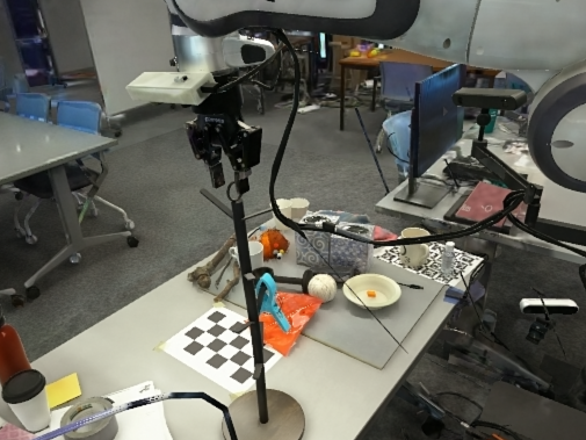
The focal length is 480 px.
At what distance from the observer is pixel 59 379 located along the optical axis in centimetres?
110.7

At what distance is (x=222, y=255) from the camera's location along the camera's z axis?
1520mm

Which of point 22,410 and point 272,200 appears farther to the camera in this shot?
point 22,410

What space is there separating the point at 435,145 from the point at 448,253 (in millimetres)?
547

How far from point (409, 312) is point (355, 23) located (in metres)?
0.97

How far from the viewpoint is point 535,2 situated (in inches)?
16.43

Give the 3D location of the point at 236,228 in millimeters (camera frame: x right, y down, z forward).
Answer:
(-90, 13, 754)

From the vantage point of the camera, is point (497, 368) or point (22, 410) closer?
point (22, 410)

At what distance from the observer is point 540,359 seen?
2140mm

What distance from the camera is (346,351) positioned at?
1156mm

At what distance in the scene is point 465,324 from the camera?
2.00 m

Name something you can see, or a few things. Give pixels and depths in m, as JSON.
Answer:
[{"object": "monitor", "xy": [428, 115], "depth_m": 1.681}, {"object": "black stand", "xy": [269, 416], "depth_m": 0.977}, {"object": "red bottle", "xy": [4, 355], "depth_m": 0.960}]

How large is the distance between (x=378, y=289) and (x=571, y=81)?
1.01 m

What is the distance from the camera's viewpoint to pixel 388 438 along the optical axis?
1793 millimetres

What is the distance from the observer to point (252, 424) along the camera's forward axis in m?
0.96

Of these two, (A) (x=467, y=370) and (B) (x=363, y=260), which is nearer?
(B) (x=363, y=260)

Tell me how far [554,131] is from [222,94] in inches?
15.72

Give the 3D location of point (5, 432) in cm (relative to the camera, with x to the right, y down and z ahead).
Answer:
(-50.8, 37.5, 82.1)
